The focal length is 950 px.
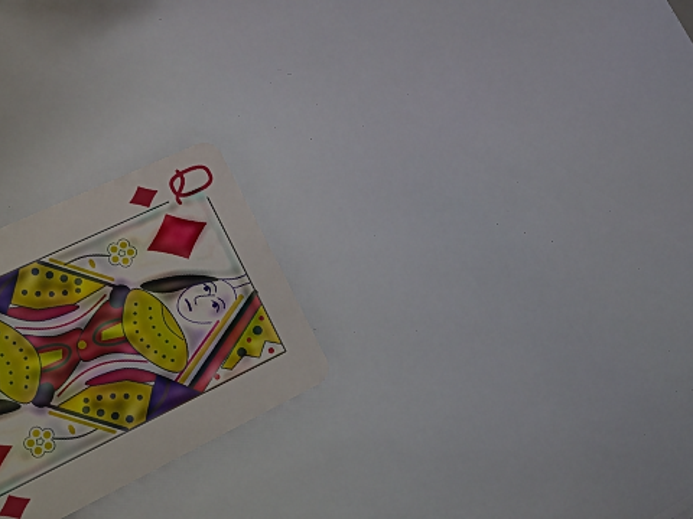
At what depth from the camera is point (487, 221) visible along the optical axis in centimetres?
20.7

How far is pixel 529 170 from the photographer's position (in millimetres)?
212

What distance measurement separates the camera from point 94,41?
0.639 feet

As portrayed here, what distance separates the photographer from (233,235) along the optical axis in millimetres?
191

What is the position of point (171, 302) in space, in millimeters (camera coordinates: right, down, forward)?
(-34, 8, 185)

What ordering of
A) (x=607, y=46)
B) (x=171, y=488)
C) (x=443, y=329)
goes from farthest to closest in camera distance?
1. (x=607, y=46)
2. (x=443, y=329)
3. (x=171, y=488)

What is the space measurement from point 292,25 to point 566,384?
9.7 cm

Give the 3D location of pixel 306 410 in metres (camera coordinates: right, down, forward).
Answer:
(-0.008, 0.030, 0.189)

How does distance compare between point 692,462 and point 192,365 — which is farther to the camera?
point 692,462

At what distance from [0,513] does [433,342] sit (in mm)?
90

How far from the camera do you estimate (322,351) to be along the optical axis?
0.19 m

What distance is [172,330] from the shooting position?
18.4cm

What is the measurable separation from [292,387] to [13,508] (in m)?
0.06

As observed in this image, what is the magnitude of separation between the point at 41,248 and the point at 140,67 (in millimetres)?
44

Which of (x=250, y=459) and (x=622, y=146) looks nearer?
(x=250, y=459)

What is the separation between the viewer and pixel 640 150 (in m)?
0.22

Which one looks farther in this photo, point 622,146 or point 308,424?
point 622,146

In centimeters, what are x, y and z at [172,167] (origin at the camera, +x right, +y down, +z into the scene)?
(-3.5, -1.9, 19.1)

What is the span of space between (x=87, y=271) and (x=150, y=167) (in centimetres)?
2.5

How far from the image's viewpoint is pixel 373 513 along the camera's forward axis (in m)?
0.19

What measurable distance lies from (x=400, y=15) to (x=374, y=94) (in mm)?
20

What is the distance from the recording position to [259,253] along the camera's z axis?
7.55 inches

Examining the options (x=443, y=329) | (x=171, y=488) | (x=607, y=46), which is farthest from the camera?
(x=607, y=46)
